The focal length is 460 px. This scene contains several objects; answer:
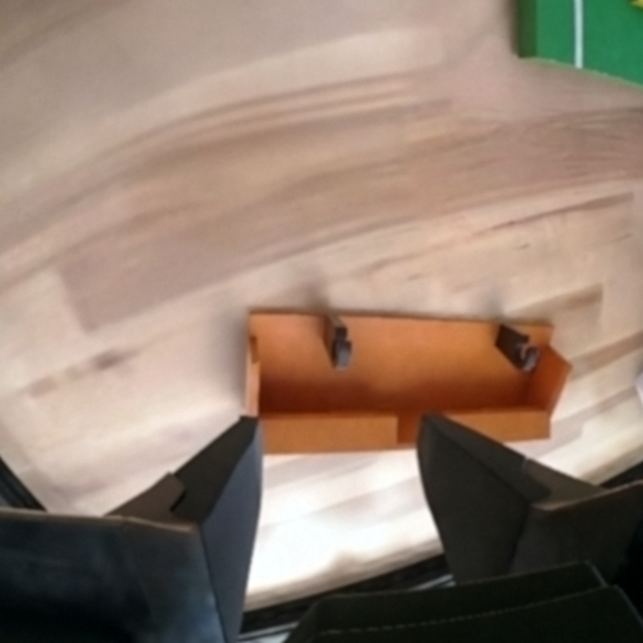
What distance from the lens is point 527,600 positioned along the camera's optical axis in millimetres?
19

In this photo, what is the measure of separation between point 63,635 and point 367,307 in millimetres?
171

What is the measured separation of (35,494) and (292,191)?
0.210 m

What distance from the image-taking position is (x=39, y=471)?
20.0cm

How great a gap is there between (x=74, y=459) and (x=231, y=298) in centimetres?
12.0

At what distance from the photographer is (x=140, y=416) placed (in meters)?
0.197

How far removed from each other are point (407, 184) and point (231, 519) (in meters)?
0.143

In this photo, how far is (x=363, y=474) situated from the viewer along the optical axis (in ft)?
0.780

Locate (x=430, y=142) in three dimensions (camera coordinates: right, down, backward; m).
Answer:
(0.042, -0.070, -0.166)

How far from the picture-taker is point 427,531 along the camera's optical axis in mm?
275

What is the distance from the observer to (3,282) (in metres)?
0.156

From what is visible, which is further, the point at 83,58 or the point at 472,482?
the point at 83,58

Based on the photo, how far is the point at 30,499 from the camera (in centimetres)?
20.0

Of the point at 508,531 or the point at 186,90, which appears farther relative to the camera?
the point at 186,90

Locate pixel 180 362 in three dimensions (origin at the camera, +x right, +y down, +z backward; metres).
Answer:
(-0.060, 0.017, -0.188)

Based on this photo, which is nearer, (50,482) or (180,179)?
(180,179)

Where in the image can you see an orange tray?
(320,355)

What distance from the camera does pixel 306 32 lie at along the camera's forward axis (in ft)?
0.460
